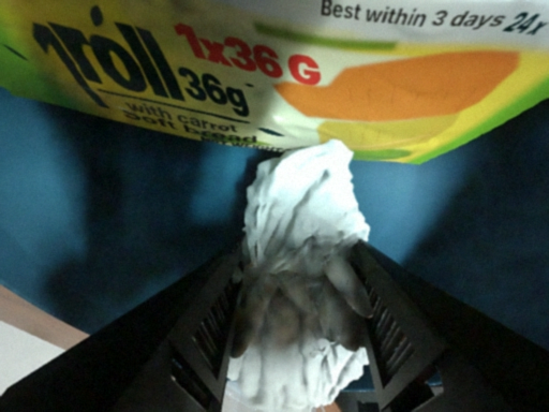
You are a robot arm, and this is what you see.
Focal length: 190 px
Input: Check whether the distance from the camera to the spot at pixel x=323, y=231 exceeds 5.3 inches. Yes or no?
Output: no
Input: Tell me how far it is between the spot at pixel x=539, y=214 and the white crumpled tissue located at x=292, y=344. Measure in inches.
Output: 4.3 inches
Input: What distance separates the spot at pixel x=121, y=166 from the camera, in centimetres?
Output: 8.7 centimetres
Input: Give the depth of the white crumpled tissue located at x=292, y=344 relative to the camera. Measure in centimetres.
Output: 9.4 centimetres
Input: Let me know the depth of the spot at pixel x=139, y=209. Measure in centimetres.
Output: 10.2 centimetres
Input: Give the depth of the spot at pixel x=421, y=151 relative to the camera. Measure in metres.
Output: 0.068 metres
